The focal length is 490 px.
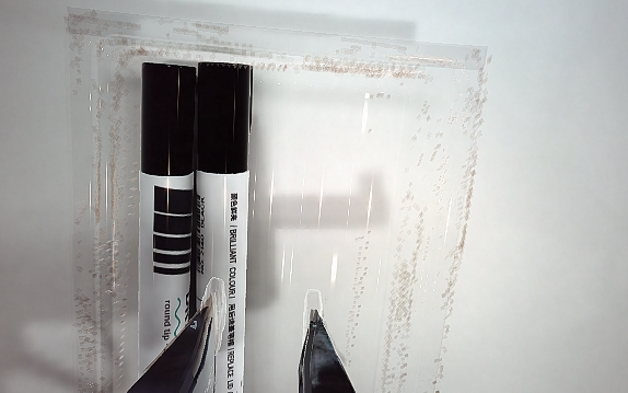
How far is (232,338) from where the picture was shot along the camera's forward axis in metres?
0.153

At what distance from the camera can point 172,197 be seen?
5.53 inches

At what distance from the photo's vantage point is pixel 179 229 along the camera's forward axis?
5.68 inches

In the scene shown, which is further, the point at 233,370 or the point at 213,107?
the point at 233,370

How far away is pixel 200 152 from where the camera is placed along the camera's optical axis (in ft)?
0.462

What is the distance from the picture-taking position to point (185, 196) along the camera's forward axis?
14.3cm

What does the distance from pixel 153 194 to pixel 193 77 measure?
35mm

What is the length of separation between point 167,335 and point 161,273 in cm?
2.1

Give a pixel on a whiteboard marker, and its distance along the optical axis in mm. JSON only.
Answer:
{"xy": [167, 279], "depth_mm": 146}

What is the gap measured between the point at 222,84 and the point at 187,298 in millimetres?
68

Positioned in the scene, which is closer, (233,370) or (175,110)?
(175,110)

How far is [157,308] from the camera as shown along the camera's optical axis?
147 millimetres

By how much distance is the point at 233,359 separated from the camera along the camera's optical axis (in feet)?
0.509

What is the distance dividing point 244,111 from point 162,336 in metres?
0.073

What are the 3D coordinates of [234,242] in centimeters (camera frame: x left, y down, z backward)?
(2.4, 1.4, -14.6)

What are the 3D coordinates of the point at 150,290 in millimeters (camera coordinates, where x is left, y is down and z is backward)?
(49, 28, -146)

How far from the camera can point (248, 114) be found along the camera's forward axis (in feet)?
0.468

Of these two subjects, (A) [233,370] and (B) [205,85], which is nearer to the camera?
(B) [205,85]
